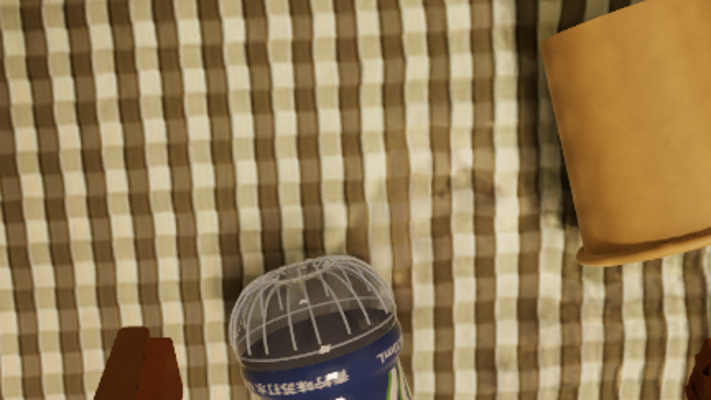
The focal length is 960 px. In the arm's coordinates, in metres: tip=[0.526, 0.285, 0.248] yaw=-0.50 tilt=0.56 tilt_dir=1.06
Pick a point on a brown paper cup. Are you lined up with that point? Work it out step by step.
Brown paper cup: at (636, 150)
Spot straight below the gripper: (393, 152)
Offset right in the picture ≈ 0.087 m
Offset up in the picture ≈ 0.008 m
Picture right, in the arm's axes = (cos(yaw), sin(yaw)) = (cos(-0.50), sin(-0.50)) = (0.878, -0.479)
Picture up, in the arm's axes = (-sin(yaw), cos(yaw)) = (0.479, 0.878)
Move = offset right × picture right + offset up × picture up = 0.087 × (0.878, -0.479) + 0.008 × (0.479, 0.878) = (0.080, -0.035) m
New position = tip + move = (0.526, 0.285) + (0.080, -0.035) = (0.606, 0.250) m
Distance to move = √(0.080² + (-0.035)²) = 0.087 m
Lined up (within 0.02 m)? 0.087 ≥ 0.02, so no
